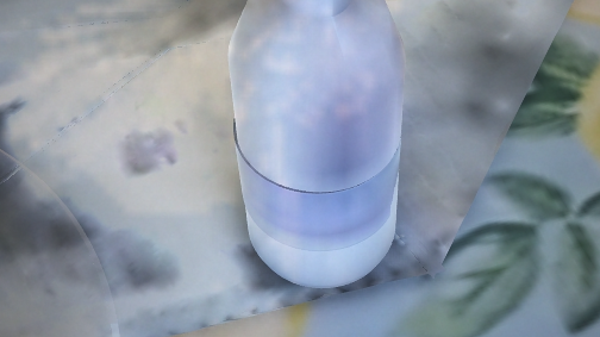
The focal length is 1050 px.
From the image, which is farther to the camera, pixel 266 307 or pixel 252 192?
pixel 266 307

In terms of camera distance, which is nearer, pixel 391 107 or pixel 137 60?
pixel 391 107

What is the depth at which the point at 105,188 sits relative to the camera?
1.166ft

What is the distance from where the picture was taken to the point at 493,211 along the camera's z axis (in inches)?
13.60

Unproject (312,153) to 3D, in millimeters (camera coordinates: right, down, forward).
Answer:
(3, -4, 271)

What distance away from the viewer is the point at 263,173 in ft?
0.95

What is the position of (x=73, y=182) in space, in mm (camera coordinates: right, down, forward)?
(-77, 5, 358)

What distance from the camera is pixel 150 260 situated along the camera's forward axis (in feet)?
1.10

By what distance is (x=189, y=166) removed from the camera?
36.0 cm

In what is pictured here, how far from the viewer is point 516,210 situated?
0.34m

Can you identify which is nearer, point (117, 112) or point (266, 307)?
point (266, 307)

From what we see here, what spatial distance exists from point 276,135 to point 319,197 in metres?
0.03

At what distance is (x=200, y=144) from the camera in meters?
0.36

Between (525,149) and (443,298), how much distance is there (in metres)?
0.07

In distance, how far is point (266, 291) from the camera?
32.8 cm

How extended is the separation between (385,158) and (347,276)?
0.05 metres

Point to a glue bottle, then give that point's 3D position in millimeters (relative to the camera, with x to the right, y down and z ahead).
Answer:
(339, 41), at (10, -31, 252)

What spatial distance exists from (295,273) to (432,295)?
1.72 inches
